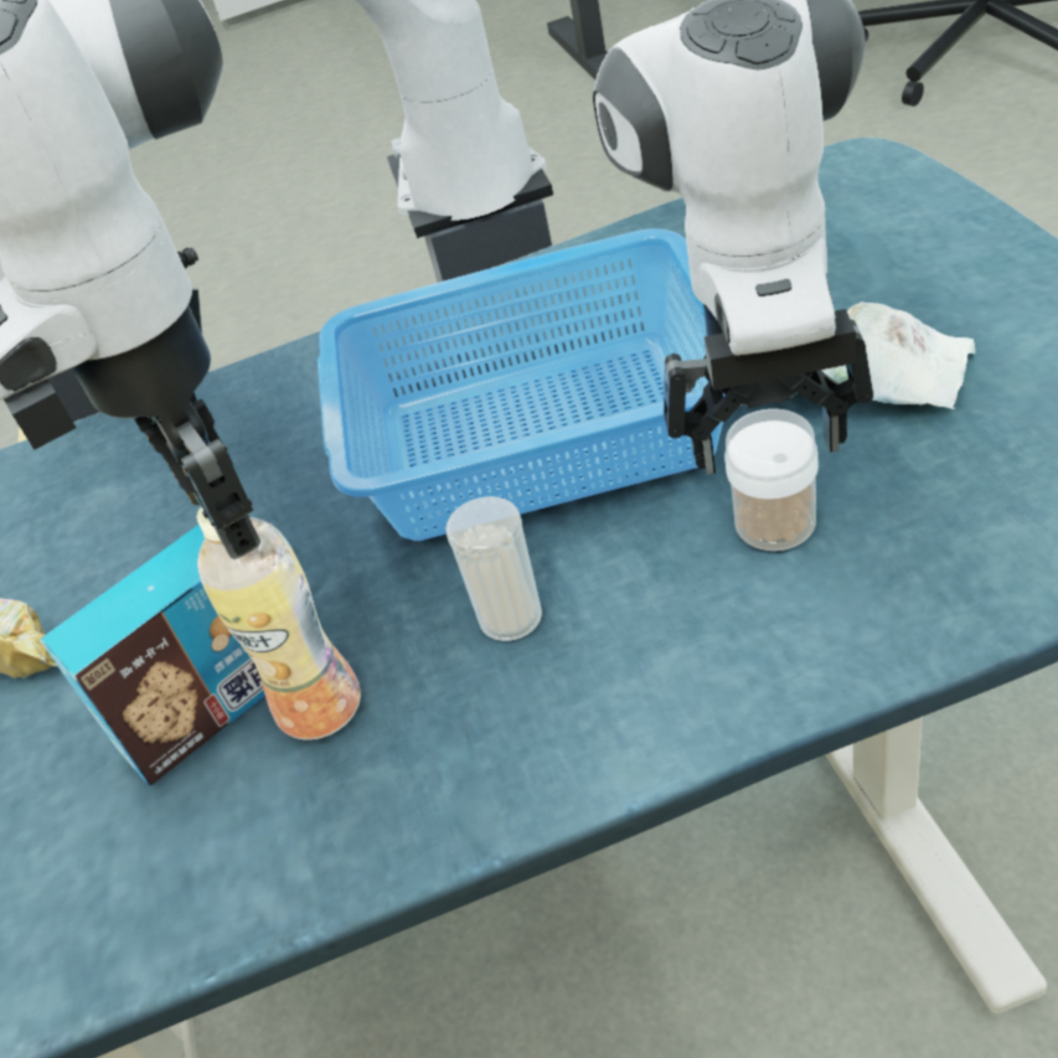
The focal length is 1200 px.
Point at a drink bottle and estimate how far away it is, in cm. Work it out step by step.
Location: (263, 594)
Endpoints: (243, 646), (316, 610)
Apparent size = √((316 - 243)² + (646 - 610)²) = 81 px
Actual size ≈ 5.7 cm
Distance from the camera = focal length × actual size / apparent size = 1200 × 5.7 / 81 = 84.4 cm
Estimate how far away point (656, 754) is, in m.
0.837
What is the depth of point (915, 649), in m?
0.852
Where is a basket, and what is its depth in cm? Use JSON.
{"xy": [376, 455], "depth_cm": 108.4}
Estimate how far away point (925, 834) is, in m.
1.530
